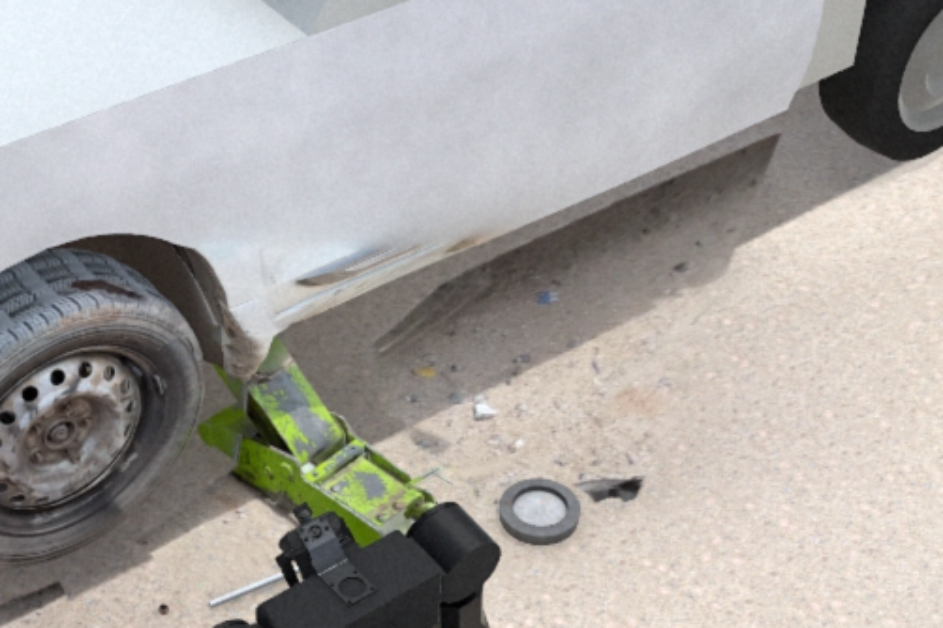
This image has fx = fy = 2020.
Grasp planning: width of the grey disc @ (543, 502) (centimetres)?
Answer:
approximately 18 centimetres
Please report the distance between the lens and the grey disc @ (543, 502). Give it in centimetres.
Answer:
approximately 448 centimetres
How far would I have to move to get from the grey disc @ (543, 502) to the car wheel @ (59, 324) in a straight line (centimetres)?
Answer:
approximately 122 centimetres
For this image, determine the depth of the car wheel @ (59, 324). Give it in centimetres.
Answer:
approximately 376 centimetres
